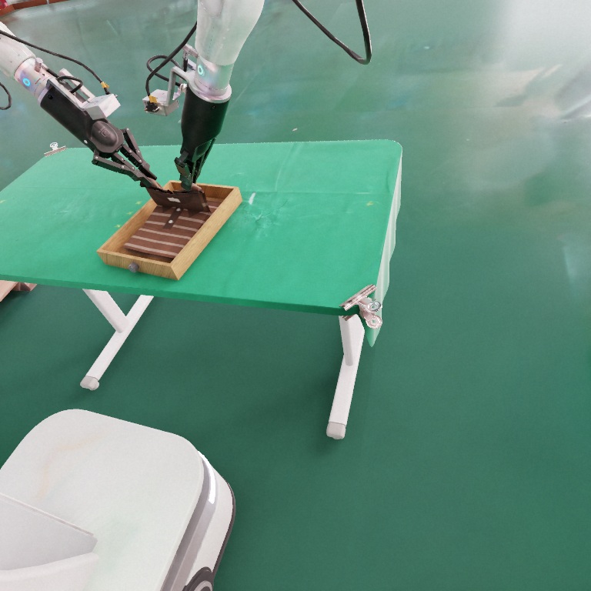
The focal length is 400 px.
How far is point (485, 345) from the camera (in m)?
1.35
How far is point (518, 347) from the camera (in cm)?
132.9
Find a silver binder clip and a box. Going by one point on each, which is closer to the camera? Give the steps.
Silver binder clip: pixel (361, 297), depth ≈ 69.5 cm
Box: pixel (111, 255), depth ≈ 85.3 cm
Depths: 69.5 < 85.3
Closer to the camera: silver binder clip
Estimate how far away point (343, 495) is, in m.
1.11
